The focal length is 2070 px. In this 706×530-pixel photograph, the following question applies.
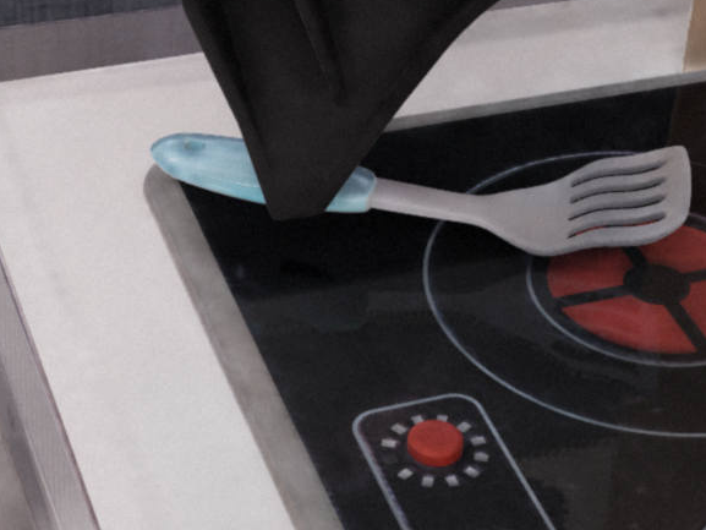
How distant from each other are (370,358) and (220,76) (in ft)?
0.232

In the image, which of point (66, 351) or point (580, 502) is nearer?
point (580, 502)

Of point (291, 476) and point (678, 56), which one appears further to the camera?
point (678, 56)

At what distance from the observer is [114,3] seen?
2.096 feet

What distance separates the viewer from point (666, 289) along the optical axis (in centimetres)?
48.2

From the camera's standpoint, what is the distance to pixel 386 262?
1.593ft

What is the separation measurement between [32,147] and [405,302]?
11.2cm

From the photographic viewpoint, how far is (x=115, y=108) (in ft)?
1.772

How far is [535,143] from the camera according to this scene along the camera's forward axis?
0.529 m

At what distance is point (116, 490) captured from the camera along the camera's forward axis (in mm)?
427

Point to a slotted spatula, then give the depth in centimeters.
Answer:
[549, 217], 47.7 centimeters

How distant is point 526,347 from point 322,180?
5.9 cm

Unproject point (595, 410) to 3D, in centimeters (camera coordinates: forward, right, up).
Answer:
(44.7, 5.2, -3.1)

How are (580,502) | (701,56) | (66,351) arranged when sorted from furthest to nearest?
(701,56)
(66,351)
(580,502)

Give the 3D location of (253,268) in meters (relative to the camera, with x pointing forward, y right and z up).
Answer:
(0.481, -0.023, -0.001)

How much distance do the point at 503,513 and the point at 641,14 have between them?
0.712ft

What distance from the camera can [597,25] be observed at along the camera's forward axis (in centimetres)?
58.6

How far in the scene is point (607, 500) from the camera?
0.425 meters
